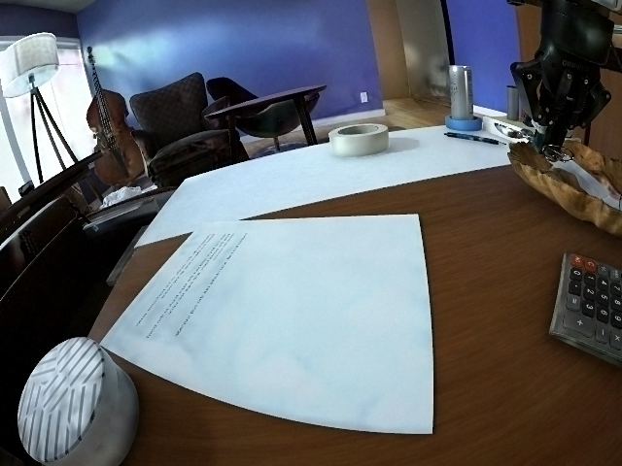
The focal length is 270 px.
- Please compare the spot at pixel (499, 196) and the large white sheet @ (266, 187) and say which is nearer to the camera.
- The spot at pixel (499, 196)
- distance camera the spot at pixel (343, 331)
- 17.1 cm
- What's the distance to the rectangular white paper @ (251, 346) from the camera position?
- 17.3 cm
